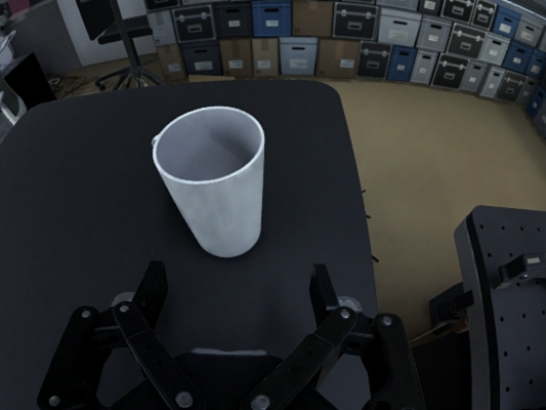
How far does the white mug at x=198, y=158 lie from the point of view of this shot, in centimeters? Roughly 26.3 centimeters from the viewpoint.
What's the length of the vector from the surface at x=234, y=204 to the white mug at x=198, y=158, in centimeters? Estimated: 7.9 centimeters.
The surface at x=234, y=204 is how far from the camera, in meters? Close to 0.210 meters.
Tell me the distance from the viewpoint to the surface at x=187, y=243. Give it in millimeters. 298 millimeters.
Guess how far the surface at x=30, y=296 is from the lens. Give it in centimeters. Looks like 24.9 centimeters.
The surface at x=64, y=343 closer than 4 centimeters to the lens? No
